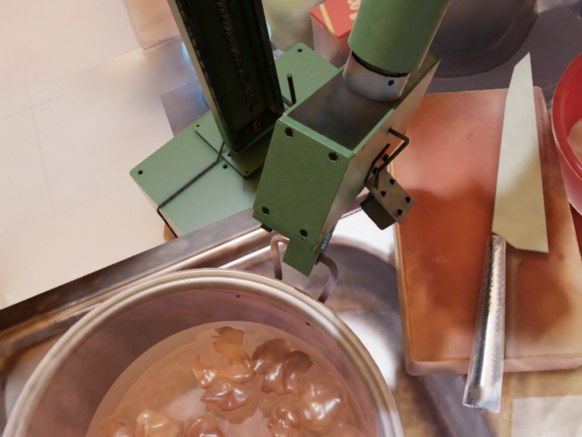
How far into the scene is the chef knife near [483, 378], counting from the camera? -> Roughly 40.1cm
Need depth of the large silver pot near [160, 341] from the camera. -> Roughly 55.1cm
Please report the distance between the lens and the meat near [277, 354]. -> Roughly 52.9cm
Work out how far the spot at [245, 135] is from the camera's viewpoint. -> Roughly 114.8cm
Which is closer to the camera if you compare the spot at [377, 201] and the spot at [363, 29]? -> The spot at [363, 29]
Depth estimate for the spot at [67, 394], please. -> Roughly 47.2cm
